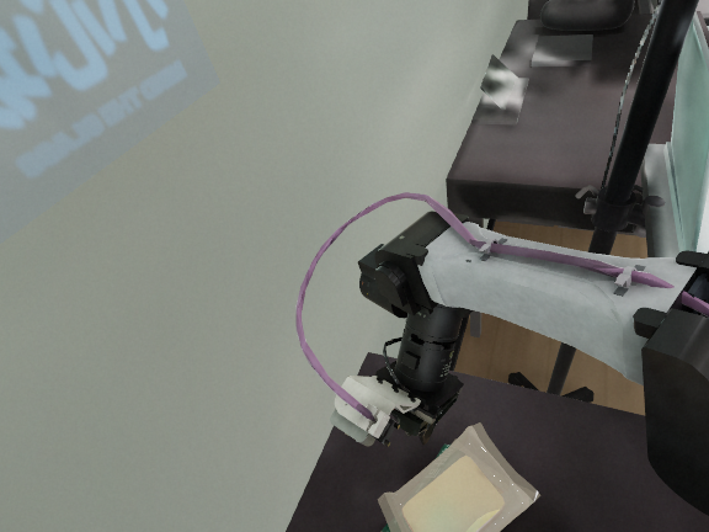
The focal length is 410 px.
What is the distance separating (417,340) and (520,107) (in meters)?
0.963

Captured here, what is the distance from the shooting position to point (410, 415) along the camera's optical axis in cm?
39.9

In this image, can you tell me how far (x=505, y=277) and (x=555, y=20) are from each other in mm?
1599

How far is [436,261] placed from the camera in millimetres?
314

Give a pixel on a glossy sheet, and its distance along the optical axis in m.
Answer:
[495,110], 1.127 m

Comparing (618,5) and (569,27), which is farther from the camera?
(569,27)

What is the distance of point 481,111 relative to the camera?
44.80 inches

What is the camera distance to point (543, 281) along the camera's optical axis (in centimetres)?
24.4

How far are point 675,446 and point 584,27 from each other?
1.671 m

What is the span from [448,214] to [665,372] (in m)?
0.202

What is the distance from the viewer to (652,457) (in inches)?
8.47

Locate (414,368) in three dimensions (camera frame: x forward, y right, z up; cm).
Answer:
(40.4, 6.4, -10.4)

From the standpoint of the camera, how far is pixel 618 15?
1314 millimetres

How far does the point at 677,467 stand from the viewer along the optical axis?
0.204 metres

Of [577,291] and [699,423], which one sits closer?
[699,423]

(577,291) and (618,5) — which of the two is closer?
(577,291)

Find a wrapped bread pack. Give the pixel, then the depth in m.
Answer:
(457,499), 0.445 m

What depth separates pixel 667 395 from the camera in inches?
7.08

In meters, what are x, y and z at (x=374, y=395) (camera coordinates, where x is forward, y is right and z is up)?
(0.372, 0.022, -0.119)

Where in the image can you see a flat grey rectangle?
(549,48)
